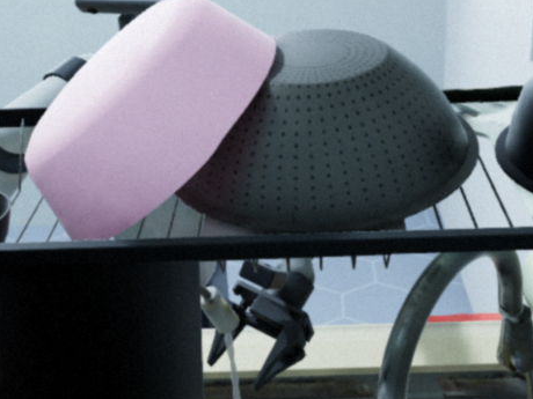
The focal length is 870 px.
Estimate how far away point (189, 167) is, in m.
0.610
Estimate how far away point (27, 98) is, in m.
1.421
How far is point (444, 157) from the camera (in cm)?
66.4
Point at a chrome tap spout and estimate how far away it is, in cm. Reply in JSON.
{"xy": [423, 301], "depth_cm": 75.9}
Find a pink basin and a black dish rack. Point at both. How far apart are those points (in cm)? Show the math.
Pink basin: at (201, 64), depth ~ 62.1 cm
Black dish rack: at (232, 249), depth ~ 59.6 cm
Gap across the image ~ 13.3 cm
Depth gap = 62.1 - 59.6 = 2.5 cm
Distance = sqrt(gap across the image**2 + depth gap**2) = sqrt(13.3**2 + 2.5**2) = 13.5 cm
